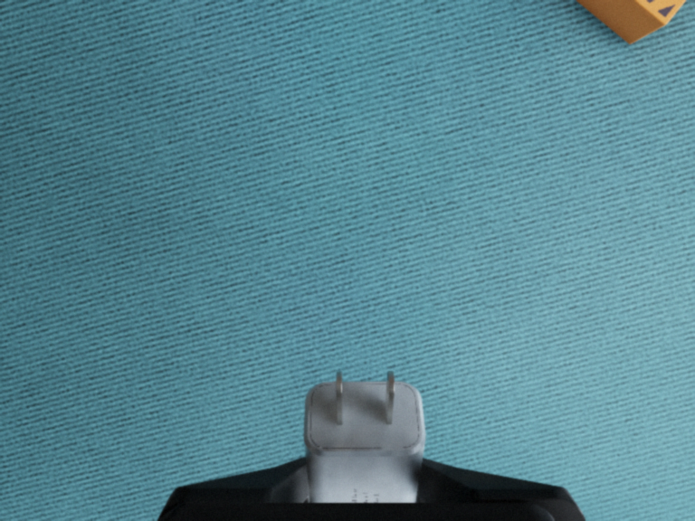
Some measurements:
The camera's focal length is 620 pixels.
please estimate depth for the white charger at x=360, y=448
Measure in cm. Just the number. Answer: 15.5
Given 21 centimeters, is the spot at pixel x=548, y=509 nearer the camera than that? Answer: yes
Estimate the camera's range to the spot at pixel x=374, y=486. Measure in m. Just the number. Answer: 0.164
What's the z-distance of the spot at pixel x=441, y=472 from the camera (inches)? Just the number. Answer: 5.6
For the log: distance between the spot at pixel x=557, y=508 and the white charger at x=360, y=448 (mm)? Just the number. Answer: 55
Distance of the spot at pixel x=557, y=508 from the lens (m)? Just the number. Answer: 0.112
